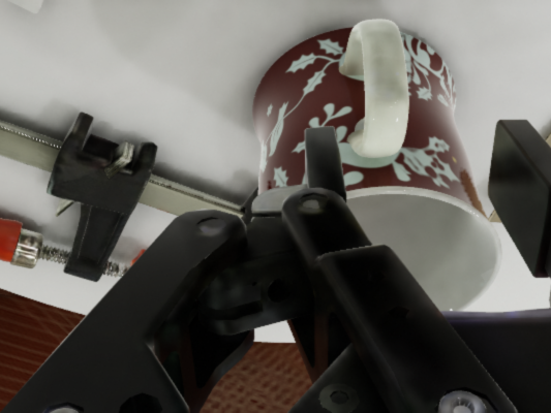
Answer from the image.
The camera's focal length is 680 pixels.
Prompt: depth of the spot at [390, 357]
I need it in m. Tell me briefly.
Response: About 0.083m.

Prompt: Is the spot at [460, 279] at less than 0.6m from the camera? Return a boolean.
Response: true

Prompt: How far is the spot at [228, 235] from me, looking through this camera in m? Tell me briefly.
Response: About 0.117m.

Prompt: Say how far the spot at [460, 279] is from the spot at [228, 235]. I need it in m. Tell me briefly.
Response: About 0.174m.

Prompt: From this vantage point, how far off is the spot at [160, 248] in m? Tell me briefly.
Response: I'd say 0.114m.

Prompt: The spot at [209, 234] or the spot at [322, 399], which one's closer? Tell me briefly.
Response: The spot at [322, 399], by the look of it.

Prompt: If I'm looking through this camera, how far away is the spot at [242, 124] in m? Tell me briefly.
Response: 0.318m from the camera.

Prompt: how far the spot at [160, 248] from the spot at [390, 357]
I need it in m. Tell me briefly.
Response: ~0.047m

